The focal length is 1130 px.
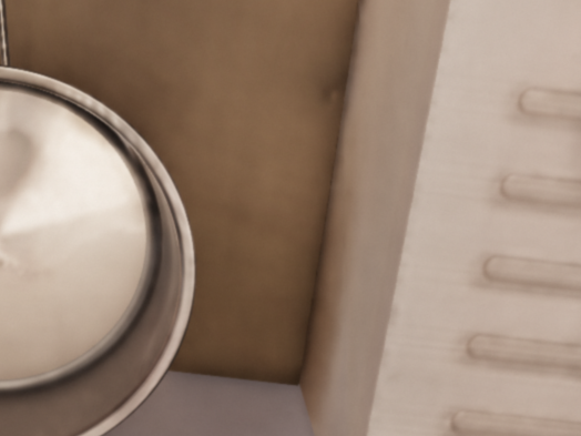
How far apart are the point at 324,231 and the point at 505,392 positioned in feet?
0.323

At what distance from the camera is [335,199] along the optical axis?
328 millimetres

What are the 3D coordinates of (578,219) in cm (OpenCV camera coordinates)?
(6.1, 0.0, 24.6)

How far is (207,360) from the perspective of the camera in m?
0.343

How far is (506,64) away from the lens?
0.773ft

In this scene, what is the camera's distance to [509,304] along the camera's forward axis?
0.249m

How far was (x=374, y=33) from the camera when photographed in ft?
0.992

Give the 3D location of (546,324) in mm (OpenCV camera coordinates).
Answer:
(55, 23, 251)

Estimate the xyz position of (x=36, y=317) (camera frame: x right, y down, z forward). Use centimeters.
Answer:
(-6.5, 2.5, 28.4)

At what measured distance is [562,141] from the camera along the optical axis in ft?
0.791

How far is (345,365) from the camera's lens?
0.938 ft

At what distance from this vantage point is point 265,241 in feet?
1.108

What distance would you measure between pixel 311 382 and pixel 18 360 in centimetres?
8.8

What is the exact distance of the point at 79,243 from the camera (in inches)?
11.09

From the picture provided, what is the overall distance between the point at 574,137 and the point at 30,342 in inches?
5.58

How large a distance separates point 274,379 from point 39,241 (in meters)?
0.100
